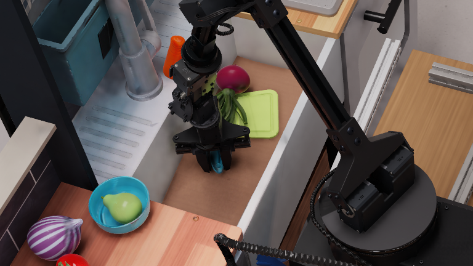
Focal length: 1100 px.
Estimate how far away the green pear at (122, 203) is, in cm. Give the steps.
Actual size ≈ 3.6 cm
Edges: (110, 213), (135, 195)
Apparent size = sqrt((135 - 110)^2 + (213 - 195)^2) = 31 px
Distance from the camera = focal length * actual size / apparent size = 1100 * 3.6 / 31 = 127.7 cm
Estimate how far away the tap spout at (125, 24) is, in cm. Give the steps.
Actual size ≈ 2.7 cm
Edges: (113, 29), (134, 22)
Apparent size = sqrt((134 - 113)^2 + (29 - 22)^2) = 22 px
Distance from the camera = focal length * actual size / apparent size = 1100 * 2.7 / 22 = 135.0 cm
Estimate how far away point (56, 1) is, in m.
1.31
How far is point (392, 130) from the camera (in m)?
1.37
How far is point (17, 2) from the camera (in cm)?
109.7
